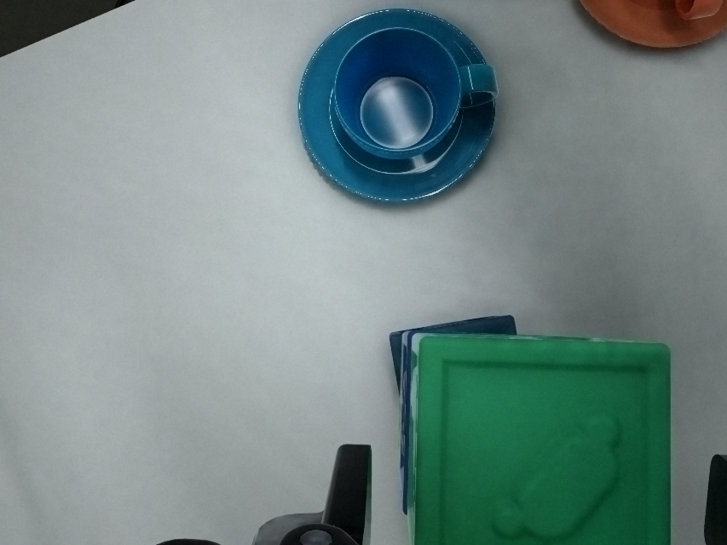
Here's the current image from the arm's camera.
Measured sideways from the fingers, the position of the blue cup at column 390, row 100 is 1.3 in to the left.
Relative to where the gripper currently aims, the spot at pixel column 377, row 217 lies 1.5 in to the left and 1.3 in up.
To center the spot at pixel column 108, row 281 on the tool axis, the gripper moves 6.9 in to the left and 0.1 in up.
The axial distance from the jaws to the spot at pixel column 377, row 217 is 8.4 in.
The approach depth from the fingertips to the blue cup at column 390, row 100 is about 8.7 in.
